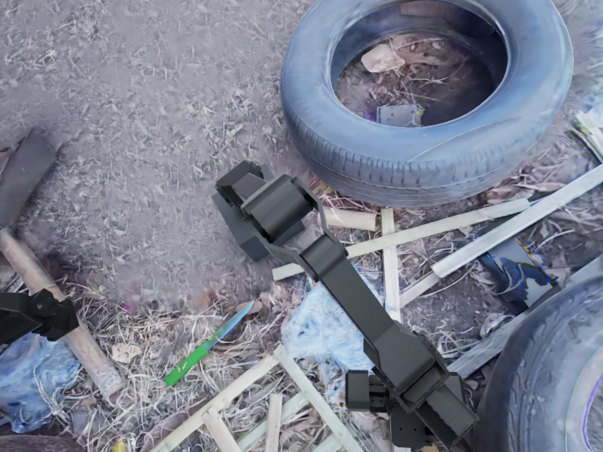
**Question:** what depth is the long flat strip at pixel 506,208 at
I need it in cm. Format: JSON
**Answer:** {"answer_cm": 80.4}

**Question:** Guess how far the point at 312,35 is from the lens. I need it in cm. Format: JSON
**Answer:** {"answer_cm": 88.6}

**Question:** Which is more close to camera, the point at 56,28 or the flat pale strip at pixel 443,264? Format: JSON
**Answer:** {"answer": "flat pale strip at pixel 443,264"}

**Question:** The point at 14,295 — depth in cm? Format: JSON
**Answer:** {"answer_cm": 66.6}

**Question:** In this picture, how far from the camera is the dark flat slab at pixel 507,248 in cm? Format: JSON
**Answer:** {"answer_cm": 78.7}

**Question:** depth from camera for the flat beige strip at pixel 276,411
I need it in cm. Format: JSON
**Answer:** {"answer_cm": 71.7}

